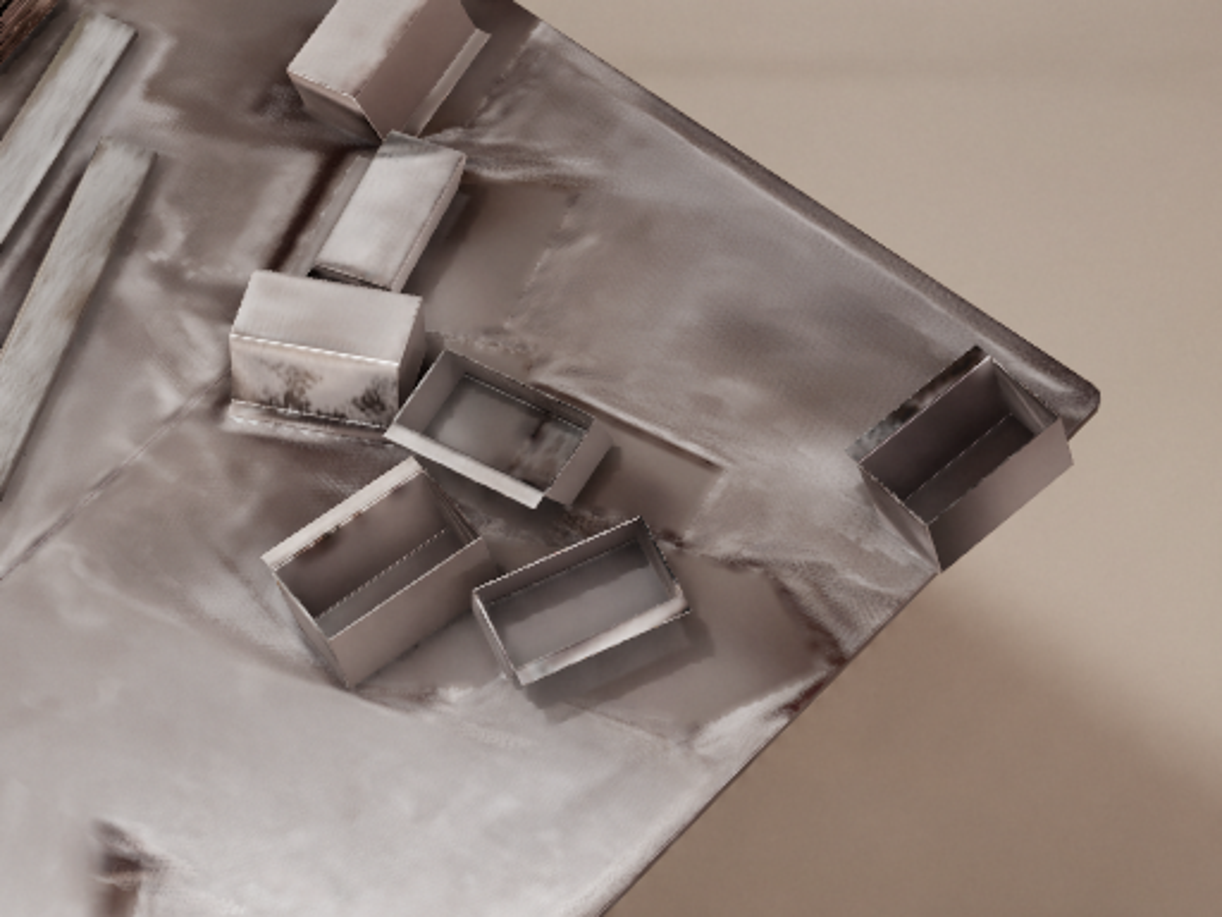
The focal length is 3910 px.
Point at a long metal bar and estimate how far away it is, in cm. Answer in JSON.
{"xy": [48, 118], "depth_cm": 227.5}
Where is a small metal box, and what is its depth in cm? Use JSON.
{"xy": [354, 591], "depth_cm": 209.9}
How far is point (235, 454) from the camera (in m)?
2.15
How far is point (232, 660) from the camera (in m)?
2.09
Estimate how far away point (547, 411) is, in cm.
214.8
